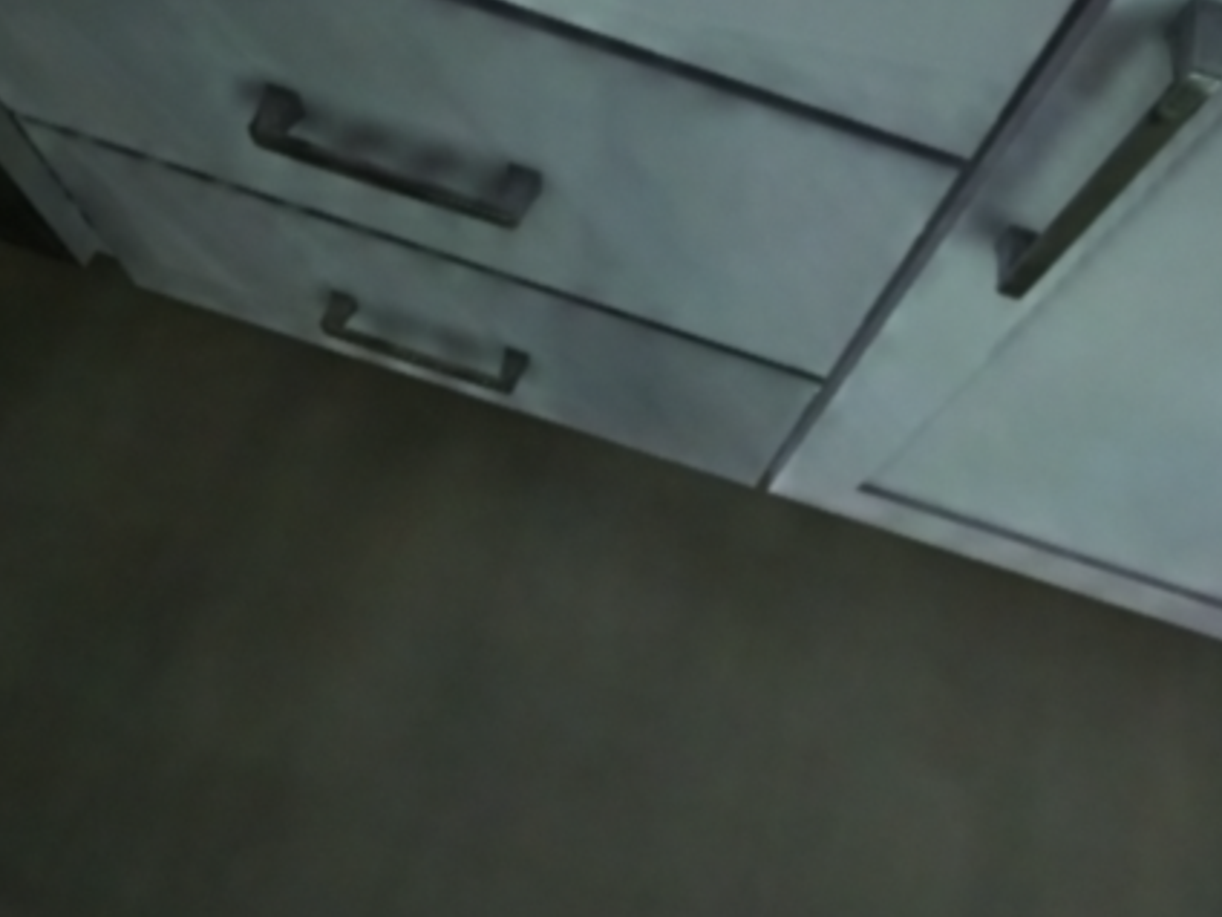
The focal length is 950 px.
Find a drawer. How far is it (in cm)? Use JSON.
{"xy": [214, 258], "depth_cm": 68.1}
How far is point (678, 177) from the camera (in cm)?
45.9
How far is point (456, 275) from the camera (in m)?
0.60
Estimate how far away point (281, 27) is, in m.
0.44
